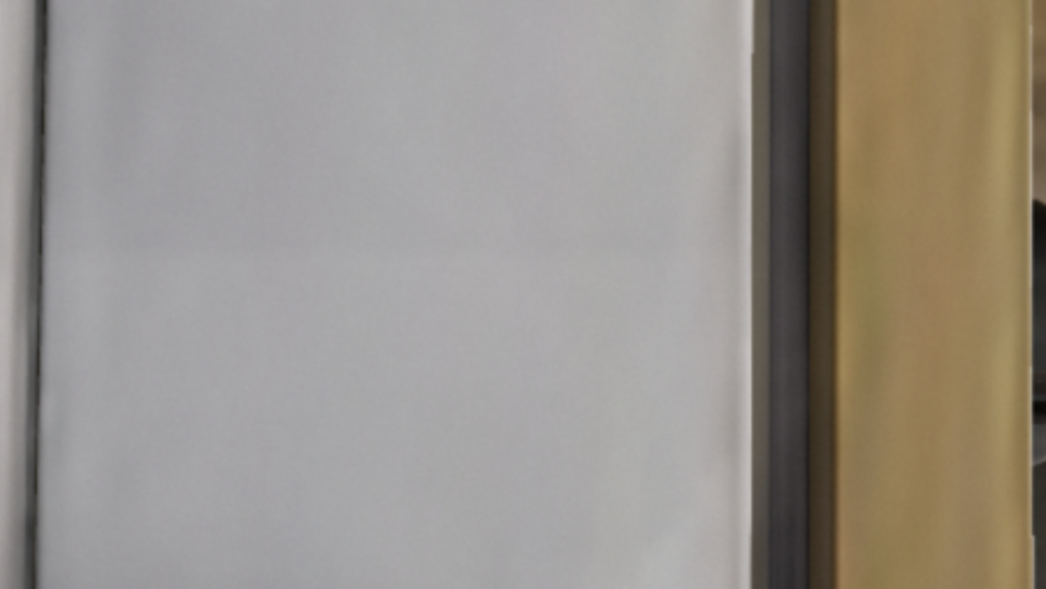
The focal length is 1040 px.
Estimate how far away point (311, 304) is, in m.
0.203
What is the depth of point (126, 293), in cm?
20.4
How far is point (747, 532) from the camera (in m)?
0.198
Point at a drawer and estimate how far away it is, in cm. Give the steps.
Pixel: (529, 506)
Edges: (39, 348), (751, 352)
Span in pixels = sqrt((751 - 39)**2 + (352 - 348)**2) = 712 px
Actual span ~ 13.9 cm
Distance = focal length * actual span / span in pixels = 1040 * 13.9 / 712 = 20.3 cm
